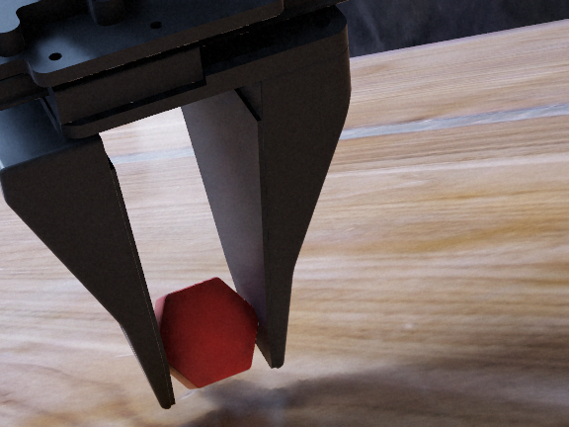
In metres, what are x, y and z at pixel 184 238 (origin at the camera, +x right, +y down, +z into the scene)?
(-0.038, 0.009, 0.649)

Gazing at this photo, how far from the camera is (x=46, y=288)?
629mm

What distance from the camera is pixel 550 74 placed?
0.816 m

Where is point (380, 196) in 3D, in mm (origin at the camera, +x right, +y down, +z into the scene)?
(34, -6, 612)

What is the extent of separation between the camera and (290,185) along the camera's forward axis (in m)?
0.355

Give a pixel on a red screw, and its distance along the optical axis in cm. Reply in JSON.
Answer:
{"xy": [220, 323], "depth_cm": 38.1}

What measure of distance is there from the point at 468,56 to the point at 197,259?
0.459 meters

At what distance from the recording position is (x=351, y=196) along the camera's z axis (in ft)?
2.073

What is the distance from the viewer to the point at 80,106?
32.3 centimetres

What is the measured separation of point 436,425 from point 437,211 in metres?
0.228

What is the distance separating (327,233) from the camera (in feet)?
1.866

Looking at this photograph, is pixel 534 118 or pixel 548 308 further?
pixel 534 118

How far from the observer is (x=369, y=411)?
1.148 ft

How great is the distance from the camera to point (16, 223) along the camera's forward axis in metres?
0.858

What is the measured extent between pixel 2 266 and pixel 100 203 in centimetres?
39.3

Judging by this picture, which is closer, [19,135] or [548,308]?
[19,135]

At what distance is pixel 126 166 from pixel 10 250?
219mm

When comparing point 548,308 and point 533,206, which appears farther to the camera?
point 533,206
